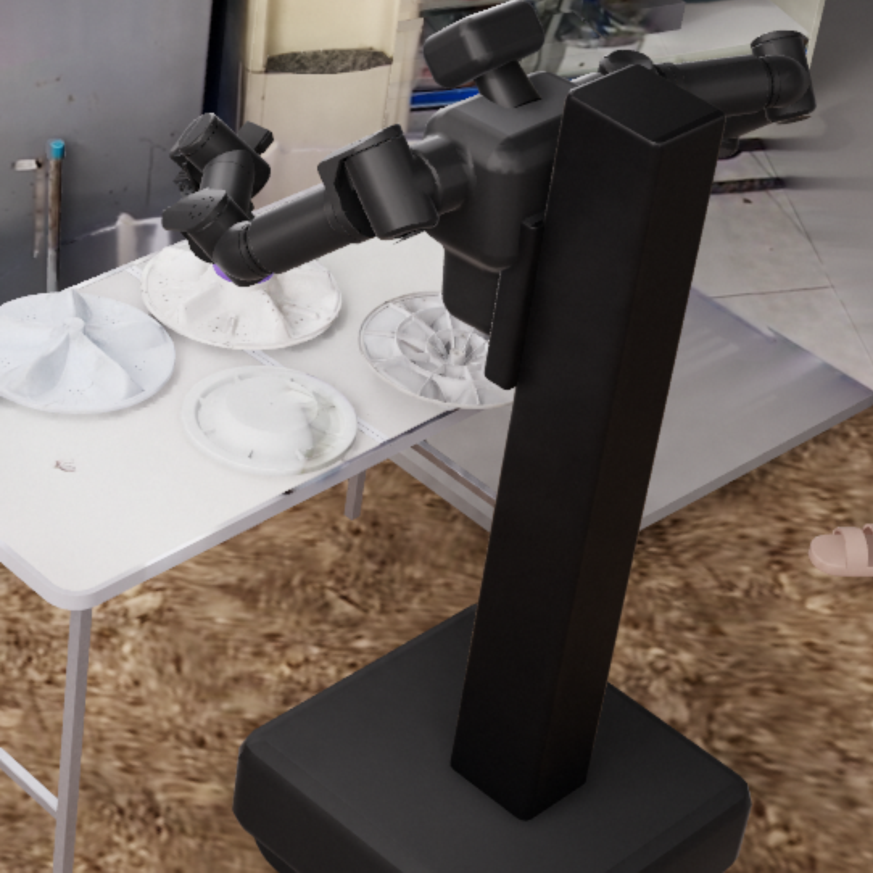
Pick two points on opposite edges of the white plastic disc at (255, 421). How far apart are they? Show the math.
Actual size ≈ 26.3 cm
Edges: (180, 421), (357, 421)
Apparent size = 357 - 180 = 177 px
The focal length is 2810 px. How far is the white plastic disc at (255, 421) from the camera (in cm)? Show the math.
Distance from the camera = focal length · actual size / apparent size = 2810 · 26.3 / 177 = 417.5 cm
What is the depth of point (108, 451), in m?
4.064
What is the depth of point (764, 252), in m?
6.059
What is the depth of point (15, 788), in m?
4.459
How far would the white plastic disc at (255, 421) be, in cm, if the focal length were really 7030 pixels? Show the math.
Distance from the camera = focal length · actual size / apparent size = 7030 · 26.3 / 177 = 1044.6 cm
